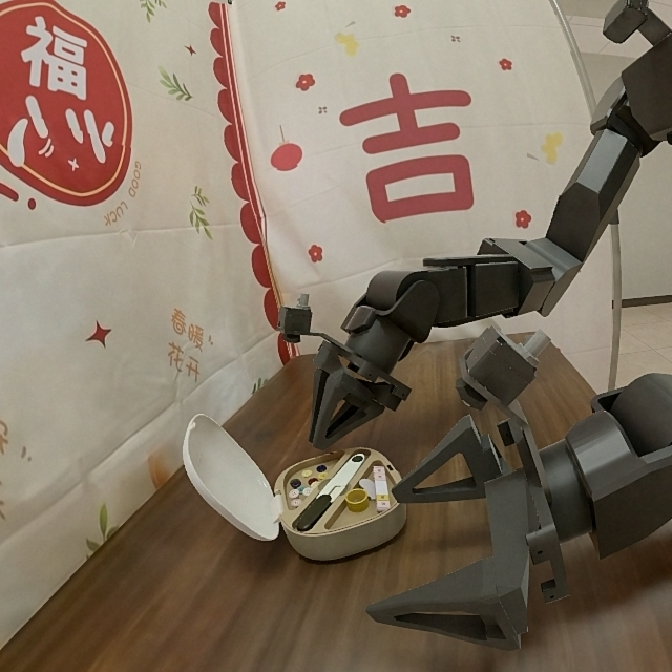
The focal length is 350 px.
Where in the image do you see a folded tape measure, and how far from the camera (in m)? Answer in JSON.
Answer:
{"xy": [382, 502], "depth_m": 0.276}

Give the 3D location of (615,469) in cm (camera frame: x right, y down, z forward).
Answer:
(12.5, 6.0, 11.2)

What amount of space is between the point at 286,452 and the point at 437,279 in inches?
11.76

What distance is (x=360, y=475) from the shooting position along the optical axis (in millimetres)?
317

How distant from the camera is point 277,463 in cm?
43.2

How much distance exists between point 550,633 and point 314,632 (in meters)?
0.17

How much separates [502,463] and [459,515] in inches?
3.92

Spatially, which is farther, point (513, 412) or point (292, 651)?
point (292, 651)

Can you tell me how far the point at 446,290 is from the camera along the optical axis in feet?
1.16

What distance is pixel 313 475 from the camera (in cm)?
34.4

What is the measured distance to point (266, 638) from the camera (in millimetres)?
190

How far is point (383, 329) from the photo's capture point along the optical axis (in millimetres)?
334

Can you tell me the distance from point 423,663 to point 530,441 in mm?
175

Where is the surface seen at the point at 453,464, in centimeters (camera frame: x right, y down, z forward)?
(13.3, 14.6, 36.3)

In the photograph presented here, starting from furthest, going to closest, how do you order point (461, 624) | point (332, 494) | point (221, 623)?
point (332, 494)
point (221, 623)
point (461, 624)

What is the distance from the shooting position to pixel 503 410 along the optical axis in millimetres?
135

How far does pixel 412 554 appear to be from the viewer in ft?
0.84

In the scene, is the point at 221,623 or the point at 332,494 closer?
the point at 221,623
